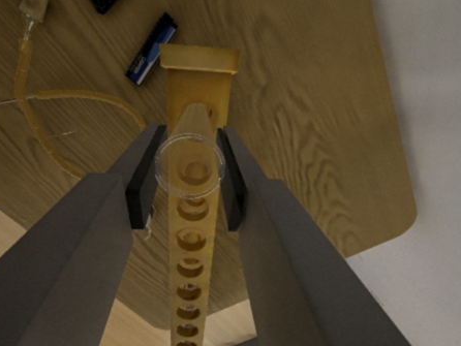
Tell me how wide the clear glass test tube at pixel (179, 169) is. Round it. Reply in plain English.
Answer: 2 cm wide.
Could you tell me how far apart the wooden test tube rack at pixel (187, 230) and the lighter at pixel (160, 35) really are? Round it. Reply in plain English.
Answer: I'd say 25 cm.
